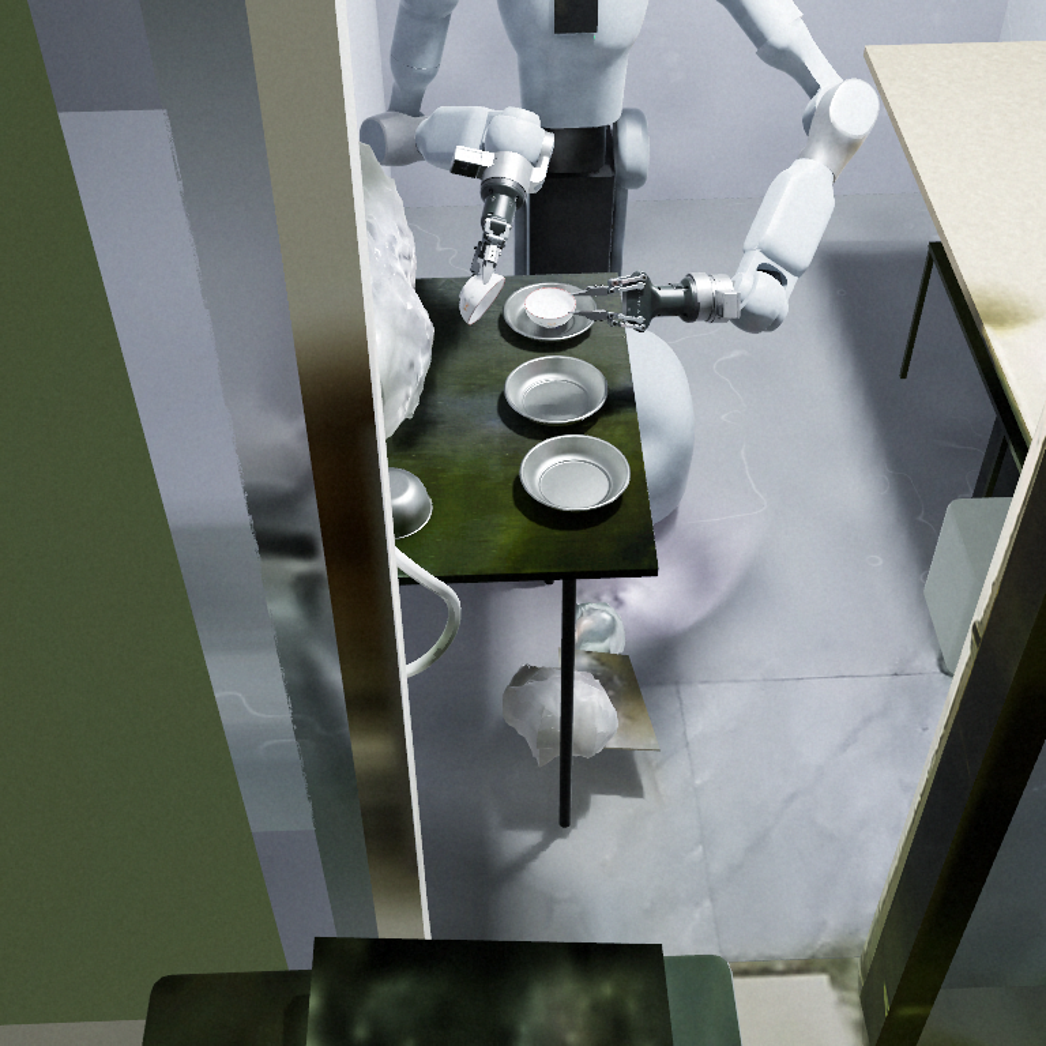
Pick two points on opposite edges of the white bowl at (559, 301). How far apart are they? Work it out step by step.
True span ~ 8.3 cm
Edge pixels: (525, 307), (574, 307)
Span in pixels = 574 - 525 = 49 px
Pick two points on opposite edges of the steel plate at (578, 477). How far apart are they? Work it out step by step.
True span ~ 16.7 cm
Edge pixels: (519, 473), (630, 473)
Span in pixels = 630 - 519 = 111 px
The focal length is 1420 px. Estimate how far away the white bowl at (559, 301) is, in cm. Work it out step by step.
Depth = focal length * true span / span in pixels = 1420 * 8.3 / 49 = 240.5 cm
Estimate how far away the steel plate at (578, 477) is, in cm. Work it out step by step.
Depth = focal length * true span / span in pixels = 1420 * 16.7 / 111 = 213.6 cm
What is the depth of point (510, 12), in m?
2.30
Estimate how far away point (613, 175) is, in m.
2.52
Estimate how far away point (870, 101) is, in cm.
226.3
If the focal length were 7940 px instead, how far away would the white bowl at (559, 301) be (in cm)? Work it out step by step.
Depth = focal length * true span / span in pixels = 7940 * 8.3 / 49 = 1344.9 cm
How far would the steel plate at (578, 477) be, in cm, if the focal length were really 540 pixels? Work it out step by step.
Depth = focal length * true span / span in pixels = 540 * 16.7 / 111 = 81.2 cm
